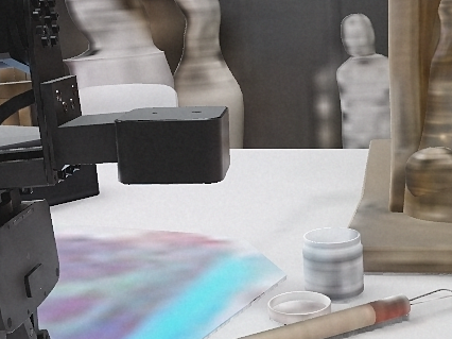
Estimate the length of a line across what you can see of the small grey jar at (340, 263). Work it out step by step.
Actual size ~ 5.4 cm
Opposite edges: (303, 265), (362, 262)
Apparent size = sqrt((362 - 303)**2 + (265 - 262)**2) = 59 px
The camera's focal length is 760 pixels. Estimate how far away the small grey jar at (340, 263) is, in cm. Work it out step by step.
Depth = focal length * actual size / apparent size = 760 * 5.4 / 59 = 69.6 cm
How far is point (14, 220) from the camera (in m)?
0.354
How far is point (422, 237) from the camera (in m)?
0.771
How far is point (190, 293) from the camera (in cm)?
74.1
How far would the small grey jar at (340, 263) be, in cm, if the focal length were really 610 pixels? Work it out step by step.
Depth = focal length * actual size / apparent size = 610 * 5.4 / 59 = 55.8 cm
